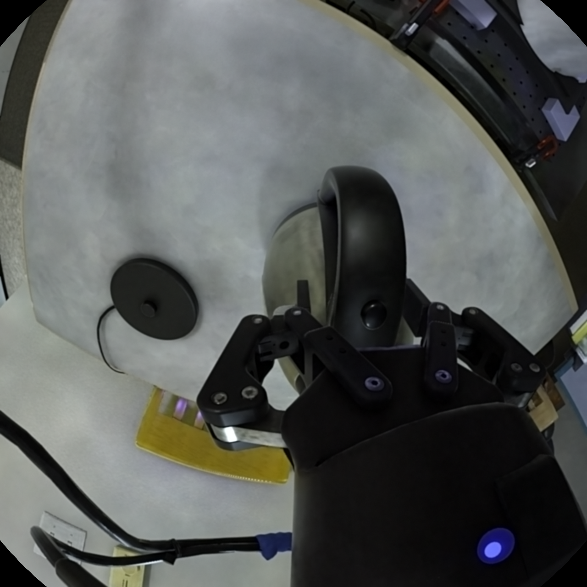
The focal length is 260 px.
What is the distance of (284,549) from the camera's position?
0.096 metres

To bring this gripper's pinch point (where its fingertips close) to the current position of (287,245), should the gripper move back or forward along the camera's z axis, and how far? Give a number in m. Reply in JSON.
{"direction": "forward", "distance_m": 0.067}

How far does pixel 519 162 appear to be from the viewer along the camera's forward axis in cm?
23.6

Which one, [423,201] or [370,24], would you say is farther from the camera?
[370,24]

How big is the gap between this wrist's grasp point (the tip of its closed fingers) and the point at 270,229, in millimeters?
182

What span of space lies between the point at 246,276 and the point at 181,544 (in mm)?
322

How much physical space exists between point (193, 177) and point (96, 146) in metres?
0.154

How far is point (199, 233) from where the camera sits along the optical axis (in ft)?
1.064

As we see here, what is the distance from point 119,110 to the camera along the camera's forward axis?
8.55 inches

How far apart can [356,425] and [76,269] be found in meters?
0.495

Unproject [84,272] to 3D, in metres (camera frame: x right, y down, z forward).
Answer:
(-0.362, -0.037, 0.356)

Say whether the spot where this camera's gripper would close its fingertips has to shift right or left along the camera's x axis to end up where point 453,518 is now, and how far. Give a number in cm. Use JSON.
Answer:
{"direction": "left", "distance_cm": 1.6}

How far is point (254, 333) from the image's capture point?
0.364ft

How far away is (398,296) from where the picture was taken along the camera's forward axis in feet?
0.430

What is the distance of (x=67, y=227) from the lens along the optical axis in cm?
30.5

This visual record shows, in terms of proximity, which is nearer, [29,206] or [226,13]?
[226,13]

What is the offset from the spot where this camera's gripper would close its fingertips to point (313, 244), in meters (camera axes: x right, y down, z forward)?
(-0.024, -0.038, 0.046)

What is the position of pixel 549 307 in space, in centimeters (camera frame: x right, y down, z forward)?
(58.7, 3.2, 40.4)

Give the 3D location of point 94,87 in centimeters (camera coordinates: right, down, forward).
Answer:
(-25.1, -25.9, 19.1)

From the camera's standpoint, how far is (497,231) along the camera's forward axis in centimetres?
31.1

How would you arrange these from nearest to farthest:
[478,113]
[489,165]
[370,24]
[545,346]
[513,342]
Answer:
[513,342] → [489,165] → [370,24] → [478,113] → [545,346]

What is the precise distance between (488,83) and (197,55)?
0.362 metres

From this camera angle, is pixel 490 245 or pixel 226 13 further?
pixel 490 245

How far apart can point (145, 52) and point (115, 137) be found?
0.375ft

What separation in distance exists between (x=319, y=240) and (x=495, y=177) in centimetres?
28.2

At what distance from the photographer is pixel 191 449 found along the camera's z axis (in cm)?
55.0

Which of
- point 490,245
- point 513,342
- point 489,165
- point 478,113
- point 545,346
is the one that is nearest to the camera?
point 513,342
